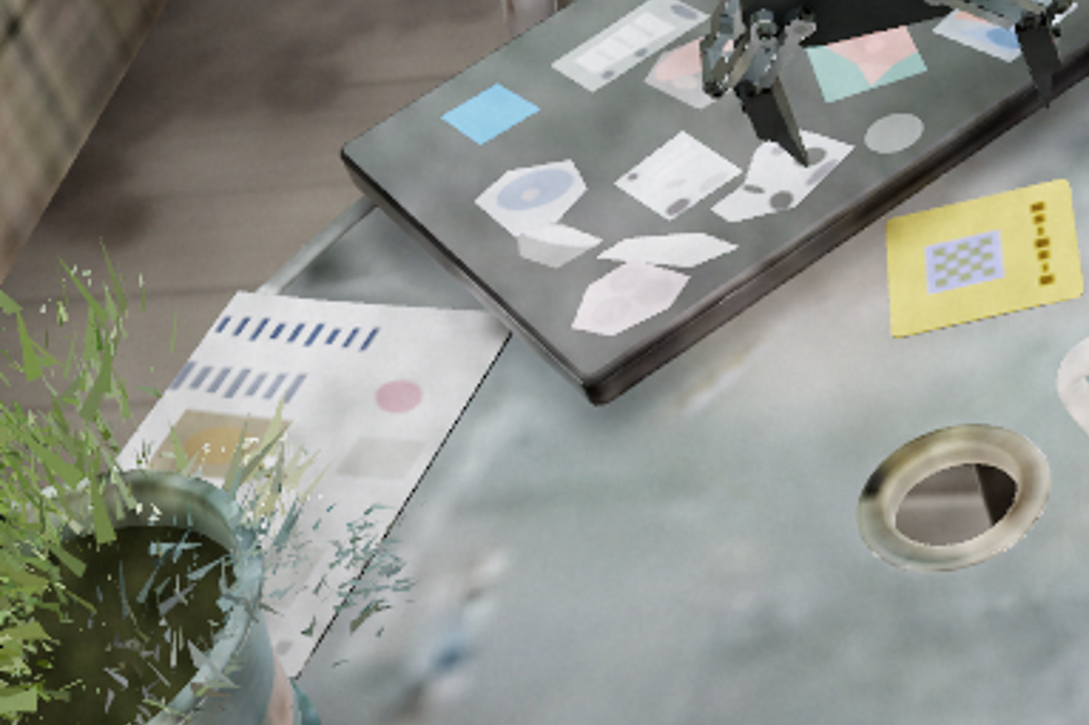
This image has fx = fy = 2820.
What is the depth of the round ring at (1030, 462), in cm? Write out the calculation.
True size ≈ 7.7 cm
Opposite edges: (861, 537), (1046, 458)
Size in pixels = √((1046 - 861)² + (537 - 458)²) = 201 px
Distance from the camera = focal length × true size / size in pixels = 2820 × 7.7 / 201 = 108.0 cm
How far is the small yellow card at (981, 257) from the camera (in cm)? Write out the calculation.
True size ≈ 8.2 cm
Opposite edges: (887, 279), (1076, 236)
Size in pixels = √((1076 - 887)² + (279 - 236)²) = 194 px
Distance from the camera = focal length × true size / size in pixels = 2820 × 8.2 / 194 = 119.2 cm
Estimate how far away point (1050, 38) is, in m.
1.066
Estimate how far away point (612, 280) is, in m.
1.201
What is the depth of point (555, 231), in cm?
123.6
